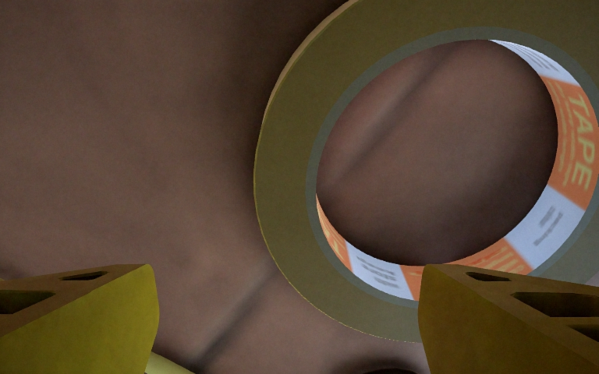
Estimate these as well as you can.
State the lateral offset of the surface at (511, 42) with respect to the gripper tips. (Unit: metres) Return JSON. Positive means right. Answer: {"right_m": 0.052}
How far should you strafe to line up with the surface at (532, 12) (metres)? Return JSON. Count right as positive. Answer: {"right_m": 0.055}
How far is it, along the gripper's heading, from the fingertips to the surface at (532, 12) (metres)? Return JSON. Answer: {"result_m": 0.036}
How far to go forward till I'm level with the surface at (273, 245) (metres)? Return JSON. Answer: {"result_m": 0.036}
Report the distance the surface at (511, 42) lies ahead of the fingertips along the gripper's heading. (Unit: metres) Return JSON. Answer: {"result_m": 0.037}
